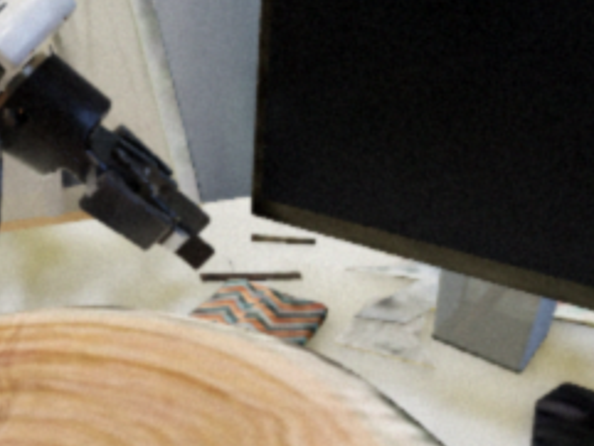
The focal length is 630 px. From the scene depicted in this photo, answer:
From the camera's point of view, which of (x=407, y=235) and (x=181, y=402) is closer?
(x=181, y=402)

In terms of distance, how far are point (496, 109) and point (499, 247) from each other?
0.068 meters

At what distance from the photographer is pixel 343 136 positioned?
331 mm

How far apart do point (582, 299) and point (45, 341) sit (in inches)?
10.29

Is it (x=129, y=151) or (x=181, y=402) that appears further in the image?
(x=129, y=151)

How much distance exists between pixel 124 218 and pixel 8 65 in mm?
115

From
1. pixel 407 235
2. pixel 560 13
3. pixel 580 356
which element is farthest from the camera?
pixel 580 356

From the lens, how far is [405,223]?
330mm

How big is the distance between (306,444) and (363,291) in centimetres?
27.5

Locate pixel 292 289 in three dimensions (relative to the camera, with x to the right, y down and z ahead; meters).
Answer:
(-0.004, 0.055, 0.520)

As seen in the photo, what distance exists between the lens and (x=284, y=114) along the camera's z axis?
1.129ft

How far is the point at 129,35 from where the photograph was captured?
3.239 feet

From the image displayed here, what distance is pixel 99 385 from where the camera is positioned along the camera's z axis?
283 mm

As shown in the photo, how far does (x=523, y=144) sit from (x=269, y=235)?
0.343 metres

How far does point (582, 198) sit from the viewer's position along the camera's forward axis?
28.4 centimetres

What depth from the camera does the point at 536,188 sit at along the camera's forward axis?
0.292 meters

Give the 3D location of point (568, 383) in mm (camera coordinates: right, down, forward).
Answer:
(179, 106, 409)

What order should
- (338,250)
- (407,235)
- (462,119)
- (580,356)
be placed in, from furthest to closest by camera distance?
(338,250) → (580,356) → (407,235) → (462,119)

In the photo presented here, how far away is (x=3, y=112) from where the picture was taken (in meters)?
0.410

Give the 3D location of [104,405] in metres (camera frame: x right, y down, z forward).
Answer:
(-0.082, 0.078, 0.271)

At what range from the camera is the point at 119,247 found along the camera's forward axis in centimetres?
57.0

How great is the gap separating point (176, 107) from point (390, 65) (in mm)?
712

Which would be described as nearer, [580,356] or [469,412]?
[469,412]
